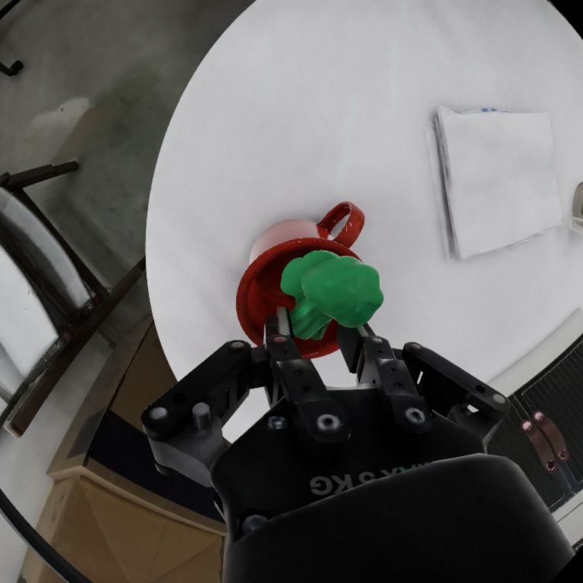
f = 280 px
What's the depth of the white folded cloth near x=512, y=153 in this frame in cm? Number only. 17
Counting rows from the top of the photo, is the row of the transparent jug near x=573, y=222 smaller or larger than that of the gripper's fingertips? smaller
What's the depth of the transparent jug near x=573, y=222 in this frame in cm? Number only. 18
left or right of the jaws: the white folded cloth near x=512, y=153 right
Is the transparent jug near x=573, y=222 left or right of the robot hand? right
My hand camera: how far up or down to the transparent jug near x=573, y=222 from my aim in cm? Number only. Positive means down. -9
